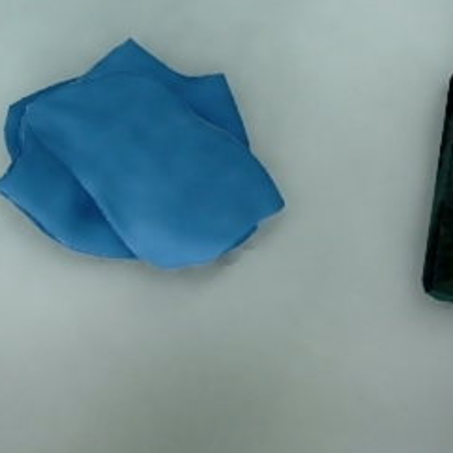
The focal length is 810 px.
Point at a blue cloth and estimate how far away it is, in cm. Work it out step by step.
Location: (145, 122)
Edge pixels: (35, 224), (239, 111)
Size in pixels = √((239 − 35)² + (224 − 111)²) = 233 px
True size ≈ 10.2 cm
Distance = focal length × true size ÷ size in pixels = 810 × 10.2 ÷ 233 = 35.5 cm
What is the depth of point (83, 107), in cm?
33.1
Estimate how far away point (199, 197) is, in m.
0.331
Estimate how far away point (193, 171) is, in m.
0.333
